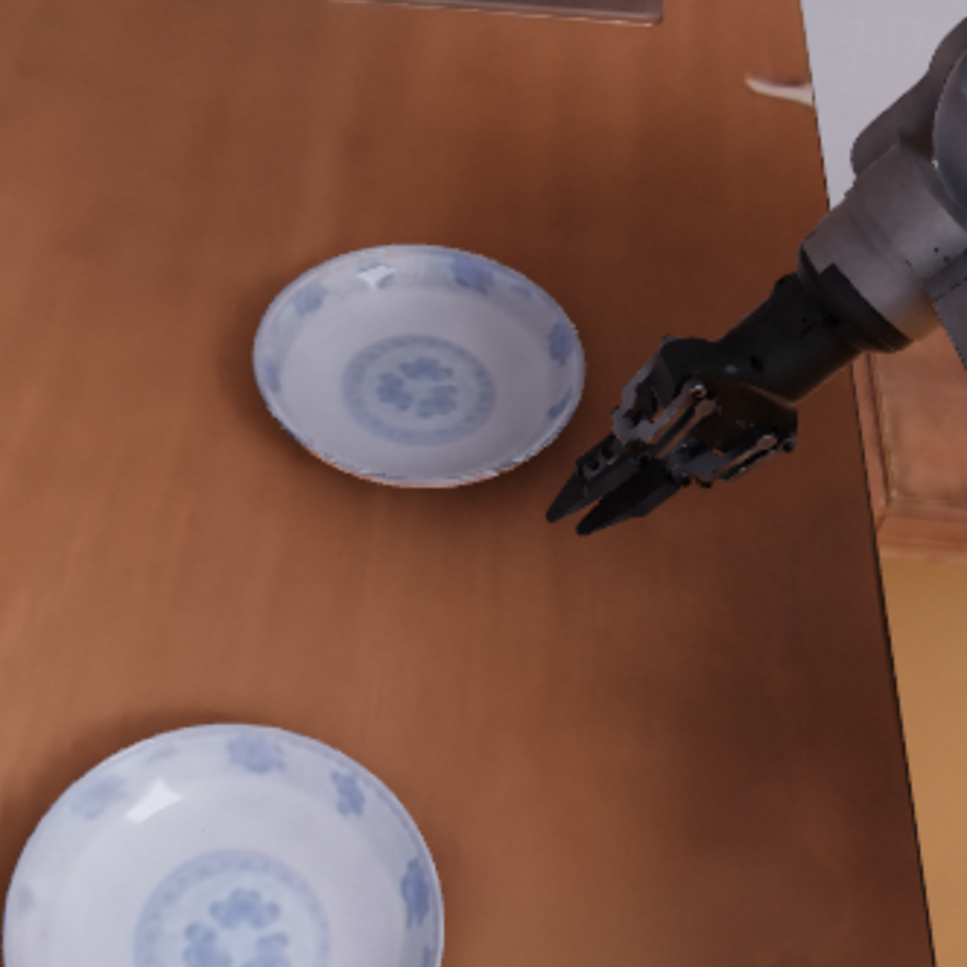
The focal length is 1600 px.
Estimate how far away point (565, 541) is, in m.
0.93
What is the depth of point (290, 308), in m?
1.01
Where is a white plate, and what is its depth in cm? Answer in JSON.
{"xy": [460, 372], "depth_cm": 101.2}
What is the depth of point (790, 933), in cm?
77.7
